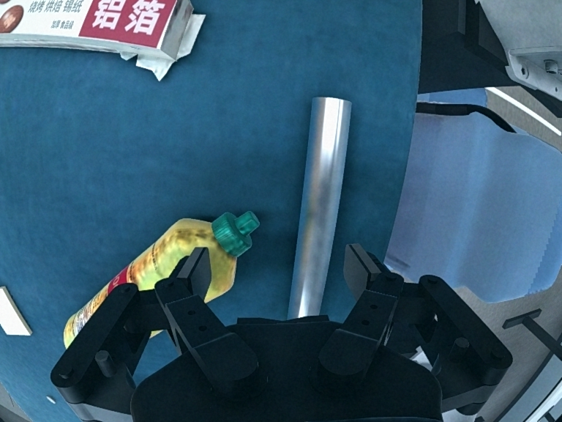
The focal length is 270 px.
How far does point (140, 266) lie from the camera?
0.169 m

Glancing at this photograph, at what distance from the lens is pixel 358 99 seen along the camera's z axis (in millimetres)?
193

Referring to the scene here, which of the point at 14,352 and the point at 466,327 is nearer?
the point at 466,327

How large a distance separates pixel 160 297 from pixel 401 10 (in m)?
0.264

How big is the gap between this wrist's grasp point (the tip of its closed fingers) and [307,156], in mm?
77

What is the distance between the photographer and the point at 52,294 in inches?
8.75

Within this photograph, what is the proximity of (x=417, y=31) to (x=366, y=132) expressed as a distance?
0.108 meters

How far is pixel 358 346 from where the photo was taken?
6.0 centimetres

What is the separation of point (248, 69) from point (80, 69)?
0.147 m

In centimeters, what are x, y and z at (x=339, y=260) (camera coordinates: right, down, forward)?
(5.3, 4.4, 23.4)

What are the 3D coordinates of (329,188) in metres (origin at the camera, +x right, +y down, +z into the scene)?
(0.033, -0.015, 0.183)

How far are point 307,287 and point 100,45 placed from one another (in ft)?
0.818

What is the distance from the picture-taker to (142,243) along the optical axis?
21.3 cm

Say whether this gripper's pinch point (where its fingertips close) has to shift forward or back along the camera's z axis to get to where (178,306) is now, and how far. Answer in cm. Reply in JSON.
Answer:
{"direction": "back", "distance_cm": 7.2}

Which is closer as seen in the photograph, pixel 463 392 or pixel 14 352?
pixel 463 392

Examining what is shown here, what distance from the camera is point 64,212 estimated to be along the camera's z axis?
7.77 inches

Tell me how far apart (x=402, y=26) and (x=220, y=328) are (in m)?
0.247

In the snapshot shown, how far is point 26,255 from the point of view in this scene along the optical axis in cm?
20.5

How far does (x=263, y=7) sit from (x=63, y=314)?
0.377 meters

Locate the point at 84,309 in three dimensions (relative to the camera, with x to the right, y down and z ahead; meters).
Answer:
(-0.176, 0.088, 0.186)

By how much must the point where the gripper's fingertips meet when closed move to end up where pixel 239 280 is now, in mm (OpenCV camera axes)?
(-35, 34, 80)

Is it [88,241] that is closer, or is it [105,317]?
[105,317]

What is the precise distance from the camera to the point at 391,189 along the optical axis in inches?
8.59

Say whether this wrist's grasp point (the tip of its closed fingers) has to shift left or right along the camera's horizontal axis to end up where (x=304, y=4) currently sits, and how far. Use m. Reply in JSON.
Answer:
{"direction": "right", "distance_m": 0.020}

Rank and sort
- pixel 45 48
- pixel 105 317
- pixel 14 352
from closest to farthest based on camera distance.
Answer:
1. pixel 105 317
2. pixel 45 48
3. pixel 14 352

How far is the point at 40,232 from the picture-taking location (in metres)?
0.200

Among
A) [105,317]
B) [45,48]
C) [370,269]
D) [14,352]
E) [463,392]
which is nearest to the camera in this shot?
[463,392]
